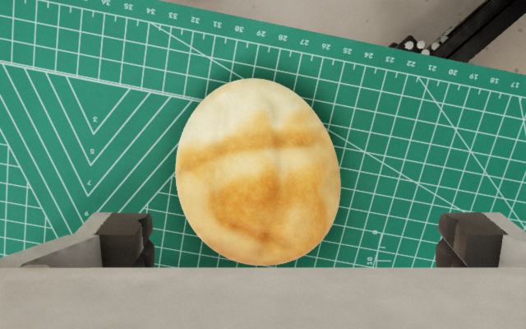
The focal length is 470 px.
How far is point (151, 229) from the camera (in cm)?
12.7
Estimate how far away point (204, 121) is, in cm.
19.4
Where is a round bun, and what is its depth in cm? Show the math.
Pixel: (238, 187)
Endpoints: (258, 78), (258, 265)
Size in pixels = 265 - 78 = 187 px
Real size ~ 8.1 cm
Depth = focal length * real size / size in pixels = 470 * 8.1 / 187 = 20.4 cm
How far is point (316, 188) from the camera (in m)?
0.192
